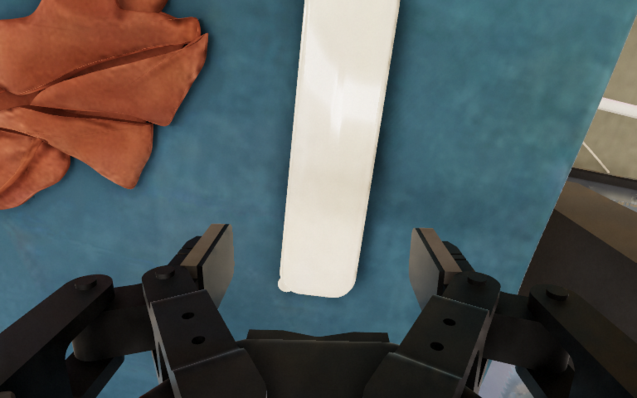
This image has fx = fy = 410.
Work out how far the spot at (300, 133) is from the camera's viewpoint. (in cm) No need to be exact. Reply in plain English.
Answer: 24 centimetres, roughly.
For the spot at (488, 3) and the spot at (569, 312), how much farther from the camera is the first? (in cm) No need to be exact. Reply in plain English.
Answer: Just about 14 centimetres.
Compute the depth of the spot at (347, 259) in camera coordinates. (in cm) No need to be exact. Reply in plain English.
Answer: The spot at (347, 259) sits about 26 centimetres away.
distance camera the spot at (211, 90)
(in cm) No need to be exact. Reply in plain English.
Answer: Close to 26 centimetres.
